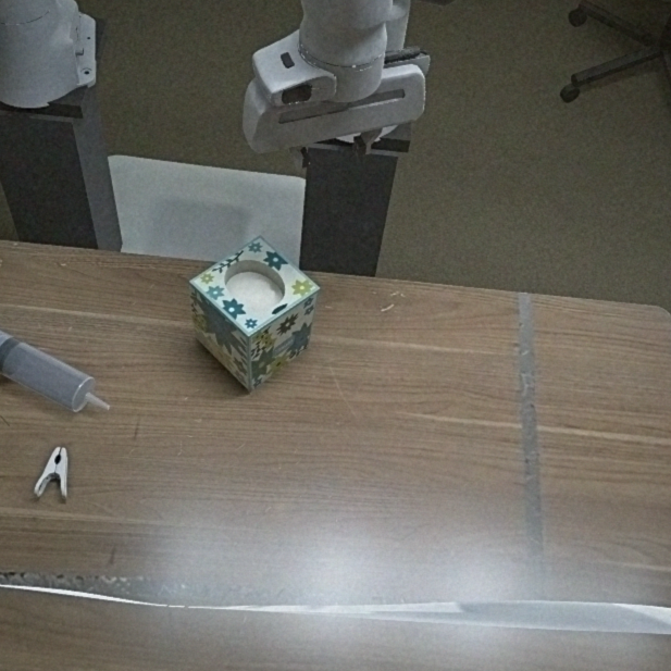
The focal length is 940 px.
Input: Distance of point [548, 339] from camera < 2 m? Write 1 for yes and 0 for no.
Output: 1
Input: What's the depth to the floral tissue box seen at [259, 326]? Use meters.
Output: Approx. 1.10 m
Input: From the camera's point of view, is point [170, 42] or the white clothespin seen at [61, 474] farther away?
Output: Point [170, 42]
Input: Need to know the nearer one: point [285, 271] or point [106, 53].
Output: Point [285, 271]
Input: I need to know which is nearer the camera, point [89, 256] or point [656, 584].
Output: Point [656, 584]
